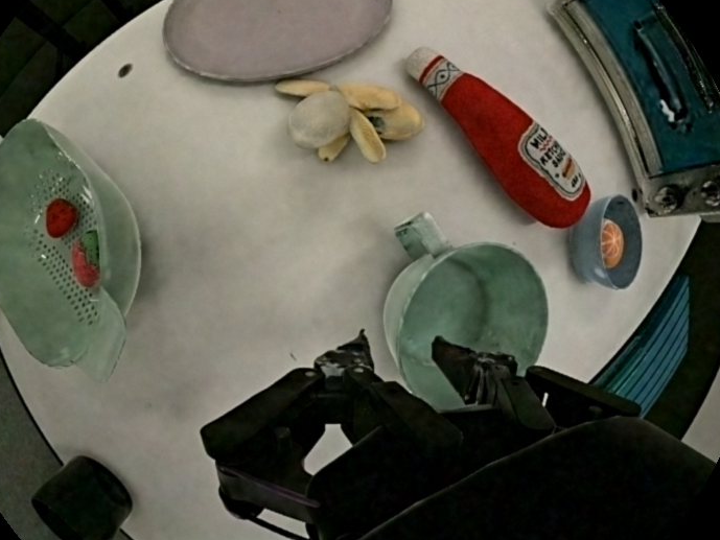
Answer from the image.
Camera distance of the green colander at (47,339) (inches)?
Roughly 6 inches
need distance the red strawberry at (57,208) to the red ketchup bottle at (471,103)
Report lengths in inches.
Roughly 17 inches
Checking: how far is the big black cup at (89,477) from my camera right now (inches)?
Roughly 7 inches
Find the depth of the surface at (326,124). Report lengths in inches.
Roughly 7 inches
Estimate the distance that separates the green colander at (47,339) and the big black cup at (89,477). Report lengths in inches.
Roughly 9 inches
